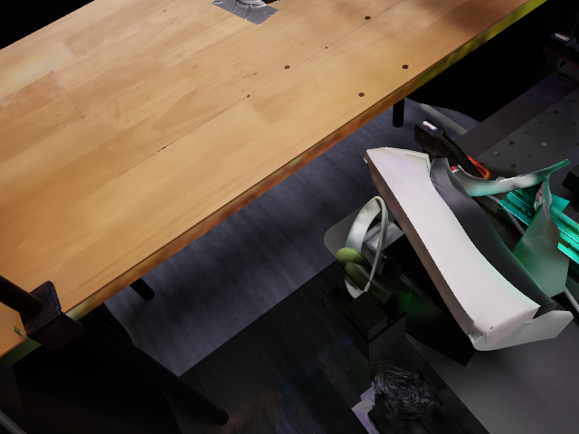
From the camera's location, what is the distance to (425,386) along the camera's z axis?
3.969 ft

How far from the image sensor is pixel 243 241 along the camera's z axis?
1.581 meters

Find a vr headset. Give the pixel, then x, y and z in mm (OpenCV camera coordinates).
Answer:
(485, 304), at (128, 57, 307)

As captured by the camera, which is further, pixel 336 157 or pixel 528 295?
pixel 336 157

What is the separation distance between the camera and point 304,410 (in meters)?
1.258

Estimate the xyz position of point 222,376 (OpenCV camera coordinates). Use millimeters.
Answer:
(-193, 456, 1344)

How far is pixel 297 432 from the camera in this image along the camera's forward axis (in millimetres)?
1232

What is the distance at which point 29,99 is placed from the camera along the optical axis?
30.43 inches

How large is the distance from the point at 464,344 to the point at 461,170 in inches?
6.72

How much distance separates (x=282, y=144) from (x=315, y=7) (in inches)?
11.82

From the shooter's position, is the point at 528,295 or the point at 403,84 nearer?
the point at 528,295

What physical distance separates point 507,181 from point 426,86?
4.199ft

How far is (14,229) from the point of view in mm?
624

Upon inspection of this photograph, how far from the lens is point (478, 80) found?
149.3 centimetres

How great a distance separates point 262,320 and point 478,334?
1148 millimetres

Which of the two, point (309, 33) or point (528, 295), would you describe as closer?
point (528, 295)

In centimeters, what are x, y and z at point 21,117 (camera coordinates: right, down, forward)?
(-42.9, -16.0, 75.2)

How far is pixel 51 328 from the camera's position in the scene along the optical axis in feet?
1.768
